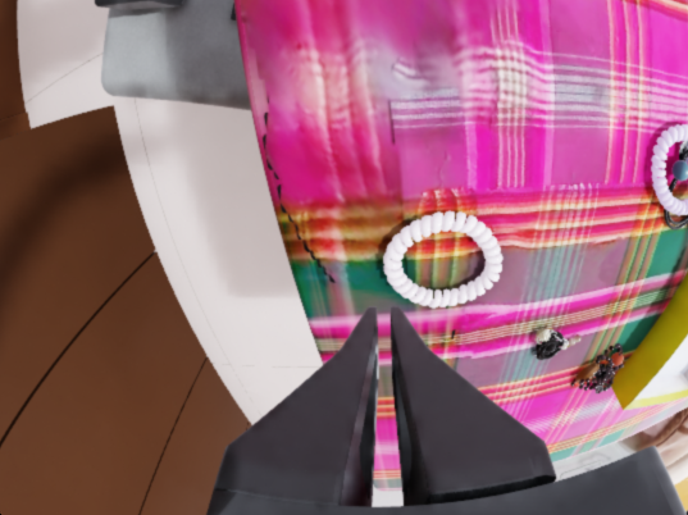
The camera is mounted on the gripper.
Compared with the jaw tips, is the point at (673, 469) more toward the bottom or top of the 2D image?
bottom
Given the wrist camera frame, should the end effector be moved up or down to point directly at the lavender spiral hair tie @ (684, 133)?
up
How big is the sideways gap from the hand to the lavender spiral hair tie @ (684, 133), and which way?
right by 16.6 cm
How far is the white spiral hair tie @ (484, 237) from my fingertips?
6.5 cm
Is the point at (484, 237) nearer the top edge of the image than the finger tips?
yes
